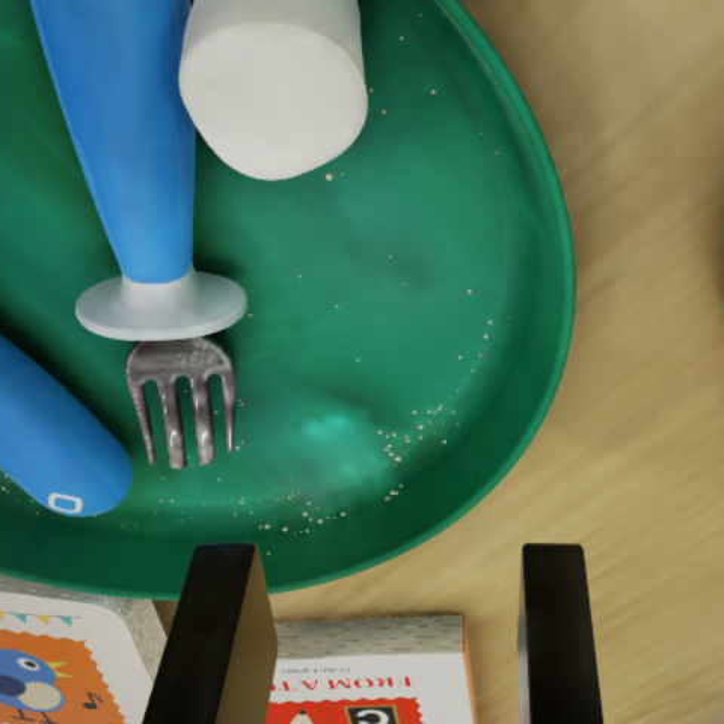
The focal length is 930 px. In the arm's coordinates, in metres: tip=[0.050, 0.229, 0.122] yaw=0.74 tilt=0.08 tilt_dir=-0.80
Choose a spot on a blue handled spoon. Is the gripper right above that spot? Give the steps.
Blue handled spoon: pixel (35, 414)
Going straight down, the gripper lands at: (420, 212)
Error right in the image ≈ -0.083 m
Error up in the image ≈ -0.041 m
Image right, in the arm's axes = (cos(yaw), sin(yaw)) = (cos(0.74), sin(0.74)) = (0.738, 0.674)
Image up, in the arm's axes = (-sin(yaw), cos(yaw)) = (-0.674, 0.738)
Move = error right × image right + error up × image up = -0.083 × (0.738, 0.674) + (-0.041) × (-0.674, 0.738) = (-0.034, -0.086) m
Goal = tip + move = (0.050, 0.229) + (-0.034, -0.086) = (0.016, 0.143) m
Length of the move = √((-0.034)² + (-0.086)²) = 0.092 m
Lined up (within 0.02 m)? 0.092 ≥ 0.02, so no
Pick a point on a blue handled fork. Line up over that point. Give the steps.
Blue handled fork: pixel (128, 101)
Going straight down, the gripper lands at: (420, 212)
Error right in the image ≈ -0.045 m
Error up in the image ≈ 0.033 m
Image right, in the arm's axes = (cos(yaw), sin(yaw)) = (cos(0.74), sin(0.74)) = (0.738, 0.674)
Image up, in the arm's axes = (-sin(yaw), cos(yaw)) = (-0.674, 0.738)
Move = error right × image right + error up × image up = -0.045 × (0.738, 0.674) + 0.033 × (-0.674, 0.738) = (-0.055, -0.006) m
Goal = tip + move = (0.050, 0.229) + (-0.055, -0.006) = (-0.005, 0.223) m
Length of the move = √((-0.055)² + (-0.006)²) = 0.055 m
Lined up before the move (within 0.02 m)? 0.055 ≥ 0.02, so no
